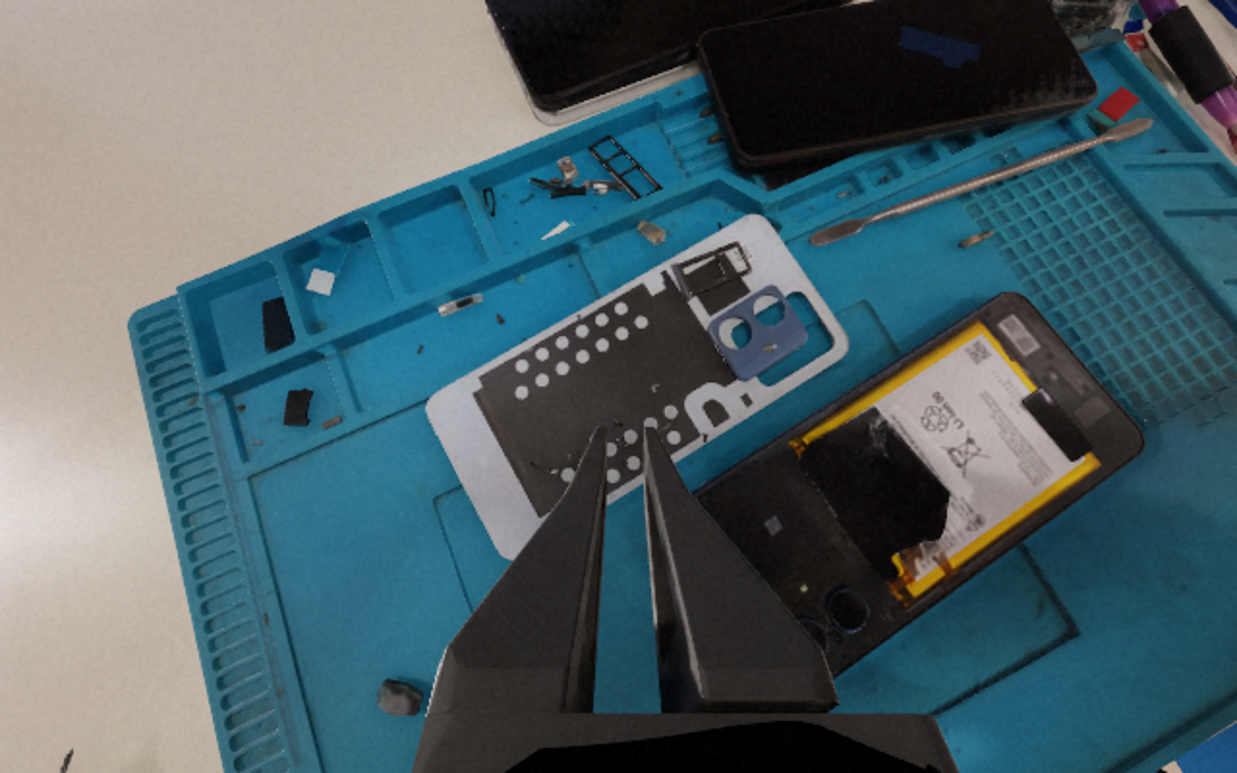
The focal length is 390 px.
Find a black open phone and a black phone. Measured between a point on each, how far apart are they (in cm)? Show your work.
Black open phone: pixel (837, 549), depth ~ 13.6 cm
Black phone: pixel (857, 80), depth ~ 16.9 cm
Offset across the image ~ 19.2 cm
Depth offset = 16.9 - 13.6 = 3.3 cm
Straight-line distance = sqrt(offset across the image**2 + depth offset**2) = sqrt(19.2**2 + 3.3**2) = 19.5 cm
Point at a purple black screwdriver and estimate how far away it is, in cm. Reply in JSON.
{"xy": [1176, 41], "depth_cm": 18.6}
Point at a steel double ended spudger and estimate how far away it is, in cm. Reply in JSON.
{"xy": [1023, 167], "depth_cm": 17.1}
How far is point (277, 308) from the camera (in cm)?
16.2
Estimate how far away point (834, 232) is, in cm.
16.8
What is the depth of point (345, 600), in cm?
14.2
